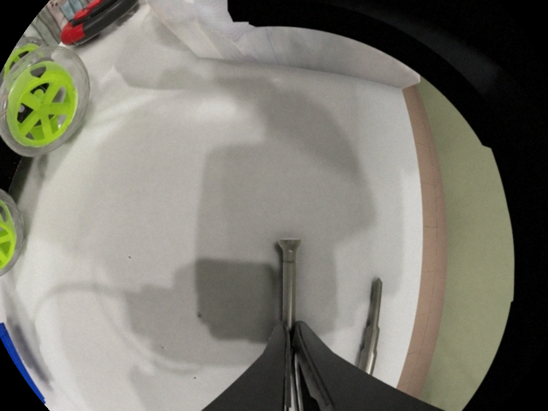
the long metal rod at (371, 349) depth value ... 8.5 centimeters.
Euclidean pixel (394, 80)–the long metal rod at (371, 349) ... 17.1 centimeters.
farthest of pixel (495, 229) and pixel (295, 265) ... Pixel (495, 229).
